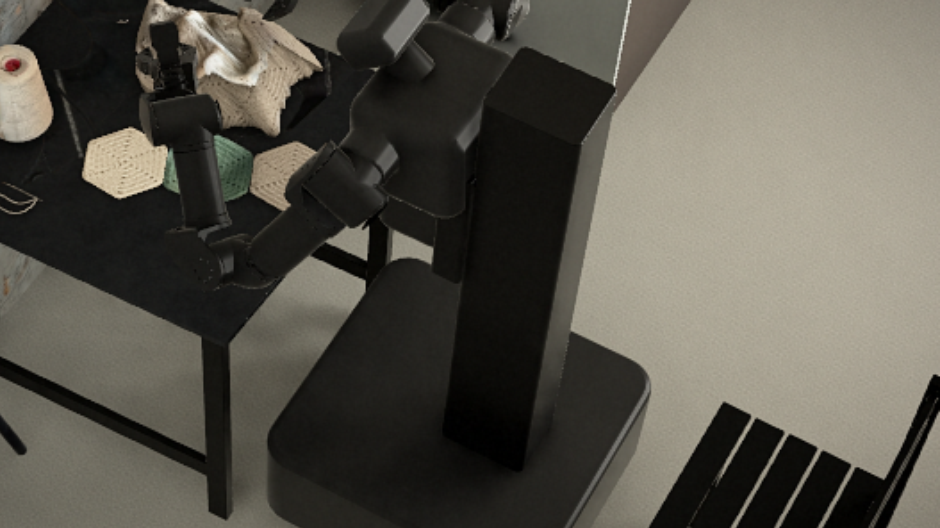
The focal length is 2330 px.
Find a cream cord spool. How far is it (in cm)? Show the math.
Position in the image: (6, 86)
Edge pixels: (16, 44), (20, 140)
Size in pixels = √((20 − 16)² + (140 − 44)²) = 96 px
Physical size ≈ 18.4 cm
Distance = focal length × physical size ÷ size in pixels = 2330 × 18.4 ÷ 96 = 446.6 cm
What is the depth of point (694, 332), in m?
5.146
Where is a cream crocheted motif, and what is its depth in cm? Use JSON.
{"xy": [127, 156], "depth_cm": 442.0}
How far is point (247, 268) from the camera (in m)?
3.983
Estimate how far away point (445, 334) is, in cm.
474.3
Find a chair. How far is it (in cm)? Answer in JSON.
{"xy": [709, 523], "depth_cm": 435.8}
